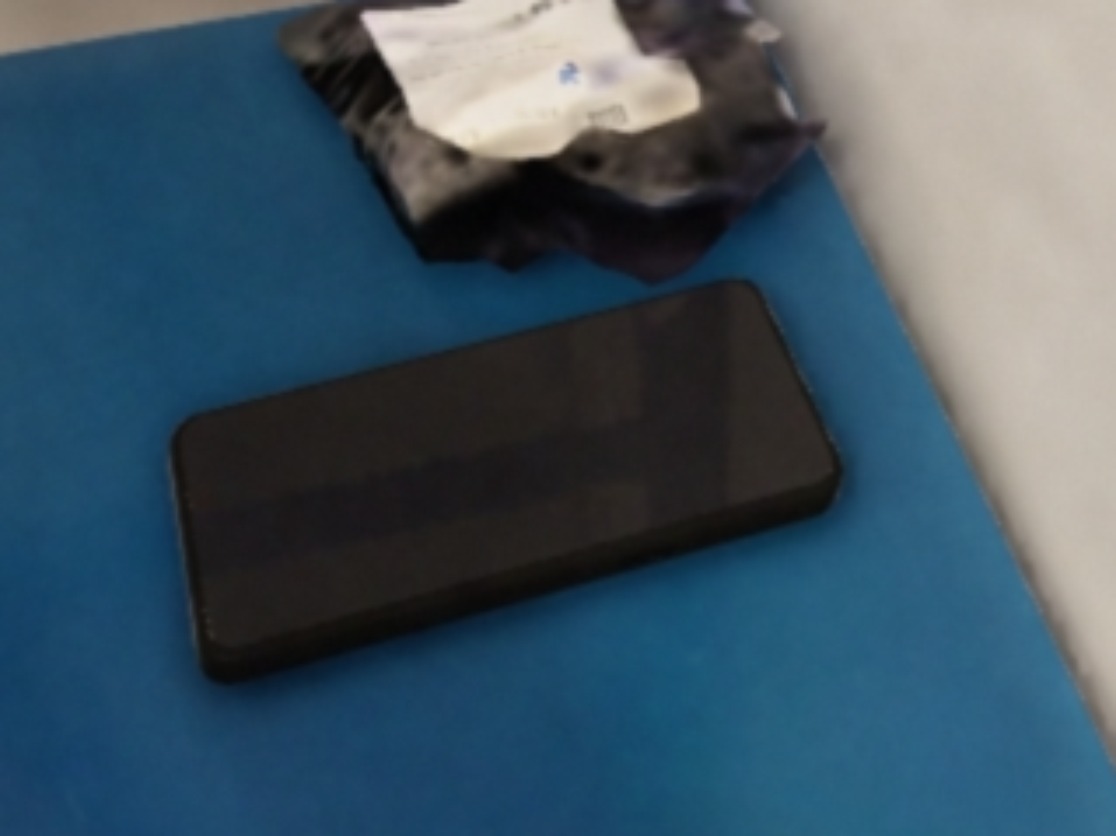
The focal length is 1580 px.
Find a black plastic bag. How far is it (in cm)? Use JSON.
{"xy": [620, 166], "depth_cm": 43.7}
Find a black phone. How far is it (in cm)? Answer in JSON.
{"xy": [495, 424], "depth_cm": 41.6}
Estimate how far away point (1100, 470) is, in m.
0.35
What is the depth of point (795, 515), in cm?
40.5
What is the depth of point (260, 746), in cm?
37.0
